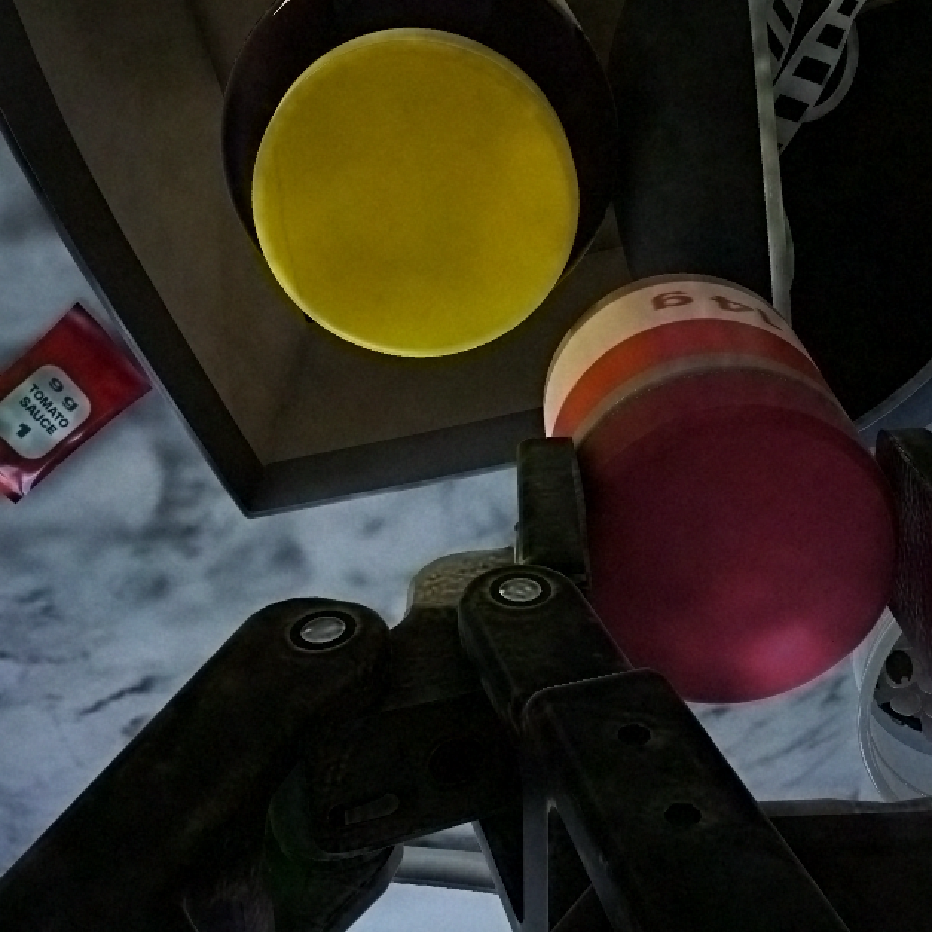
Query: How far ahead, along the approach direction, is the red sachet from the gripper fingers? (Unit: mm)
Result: Approximately 215 mm.
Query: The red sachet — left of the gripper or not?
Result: Yes.
